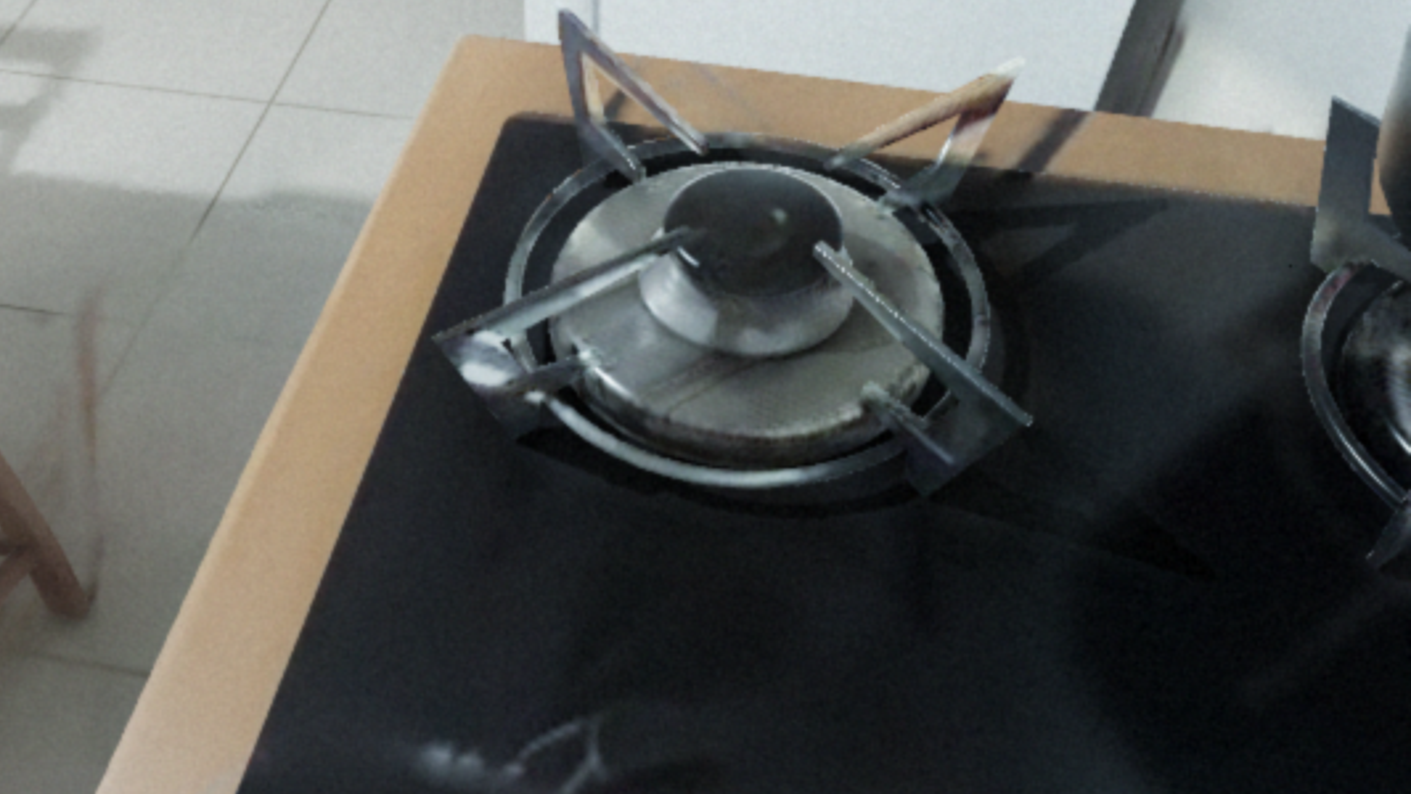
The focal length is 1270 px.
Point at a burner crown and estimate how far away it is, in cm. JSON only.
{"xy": [824, 310], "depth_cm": 35.6}
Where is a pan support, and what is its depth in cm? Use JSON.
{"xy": [972, 398], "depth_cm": 30.8}
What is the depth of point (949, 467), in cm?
32.9
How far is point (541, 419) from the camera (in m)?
0.366
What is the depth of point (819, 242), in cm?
33.5
